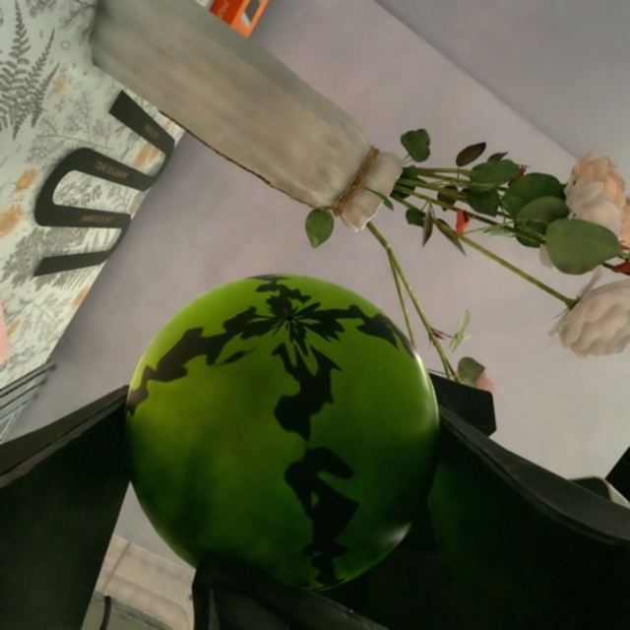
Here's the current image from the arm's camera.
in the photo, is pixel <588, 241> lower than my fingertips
No.
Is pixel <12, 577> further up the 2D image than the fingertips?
No.
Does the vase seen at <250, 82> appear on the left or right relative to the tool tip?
Left.
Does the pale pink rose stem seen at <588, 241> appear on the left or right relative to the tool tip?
Right.
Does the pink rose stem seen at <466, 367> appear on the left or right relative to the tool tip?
Right.
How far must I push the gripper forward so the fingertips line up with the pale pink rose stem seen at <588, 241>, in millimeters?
163 mm.
